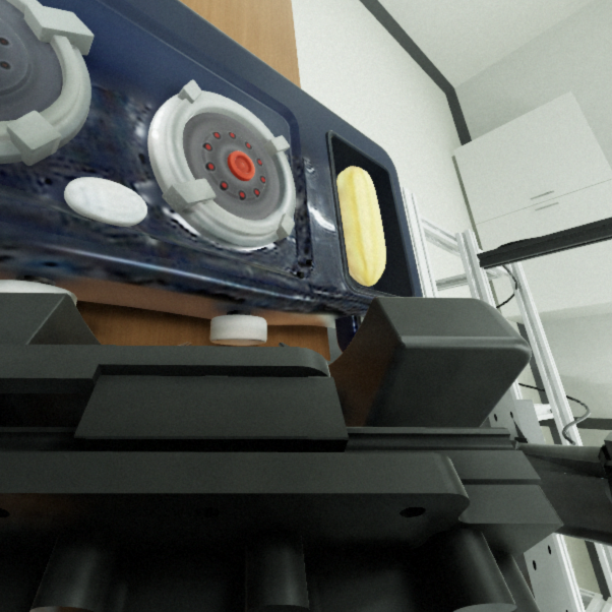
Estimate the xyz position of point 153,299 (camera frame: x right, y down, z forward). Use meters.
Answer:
(-0.067, -0.005, 0.133)

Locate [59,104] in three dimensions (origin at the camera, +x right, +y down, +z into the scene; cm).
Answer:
(-8.3, -6.9, 8.8)

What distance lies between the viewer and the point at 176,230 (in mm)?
124

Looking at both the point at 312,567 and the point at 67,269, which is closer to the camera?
the point at 312,567

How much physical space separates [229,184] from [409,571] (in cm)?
13.7

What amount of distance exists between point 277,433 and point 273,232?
0.430 feet

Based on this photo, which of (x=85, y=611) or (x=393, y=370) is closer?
(x=85, y=611)

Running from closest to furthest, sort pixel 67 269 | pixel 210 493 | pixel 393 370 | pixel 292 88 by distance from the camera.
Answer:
pixel 210 493, pixel 393 370, pixel 67 269, pixel 292 88

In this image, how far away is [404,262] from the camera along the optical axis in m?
0.257

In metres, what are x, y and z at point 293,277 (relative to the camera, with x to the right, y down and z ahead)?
(-0.009, -0.018, 0.164)

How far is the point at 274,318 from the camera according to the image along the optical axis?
18.3 centimetres

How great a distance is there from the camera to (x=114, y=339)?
138mm

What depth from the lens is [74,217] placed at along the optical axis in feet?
0.302

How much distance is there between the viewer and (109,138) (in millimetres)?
107

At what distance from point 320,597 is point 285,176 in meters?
0.164

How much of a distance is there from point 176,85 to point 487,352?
0.164 m

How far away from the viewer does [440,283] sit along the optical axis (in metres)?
0.773

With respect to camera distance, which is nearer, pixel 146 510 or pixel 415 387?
pixel 146 510

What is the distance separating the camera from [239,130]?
0.155m

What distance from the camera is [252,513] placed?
36mm

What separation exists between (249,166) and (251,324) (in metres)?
0.077

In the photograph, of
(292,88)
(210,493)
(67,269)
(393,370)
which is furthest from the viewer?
(292,88)

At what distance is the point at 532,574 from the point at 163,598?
1.187 ft
